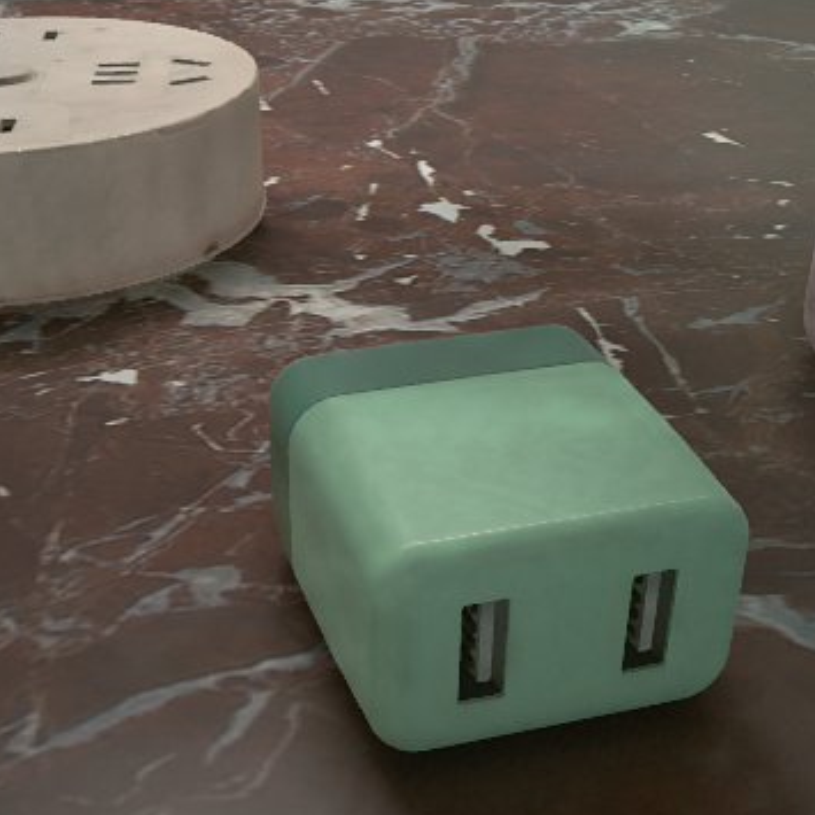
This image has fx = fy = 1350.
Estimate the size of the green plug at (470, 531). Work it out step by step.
Actual size ≈ 4.8 cm
Opposite edges: (291, 568), (720, 482)
Size in pixels = √((720 − 291)² + (568 − 482)²) = 438 px
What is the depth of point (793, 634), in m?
0.157
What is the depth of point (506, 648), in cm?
13.4
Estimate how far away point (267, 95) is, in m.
0.353
